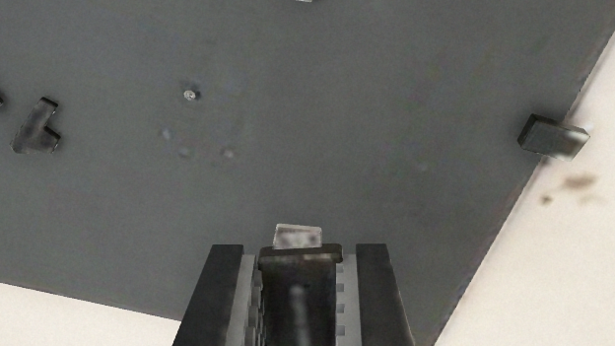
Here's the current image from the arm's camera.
- depth difference (point (512, 340) farther than point (400, 24)) (millimetres): 44
- point (512, 340) to the small dark phone component at (46, 141) dist (millimetres): 116
- estimated depth of the small dark phone component at (46, 141) (millimetres): 121
- point (198, 225) minus point (428, 35) depth (millimetres): 23
- point (94, 117) / point (400, 24) distance (millimetres): 60
- point (94, 117) camera distance (millimetres): 120
